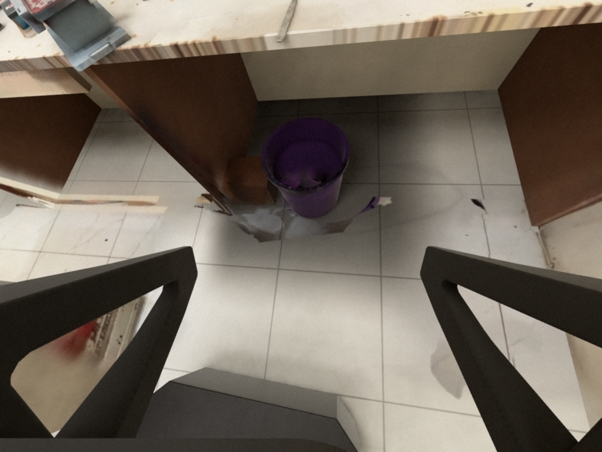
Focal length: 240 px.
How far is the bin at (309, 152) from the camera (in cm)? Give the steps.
Physical span ≈ 33.9 cm
Opposite edges: (290, 206), (316, 117)
Span in pixels = √((316 − 290)² + (206 − 117)²) = 93 px
Depth = focal length × physical span / span in pixels = 240 × 33.9 / 93 = 87.5 cm
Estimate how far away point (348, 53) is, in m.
1.079
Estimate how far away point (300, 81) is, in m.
1.230
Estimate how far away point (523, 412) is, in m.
0.062
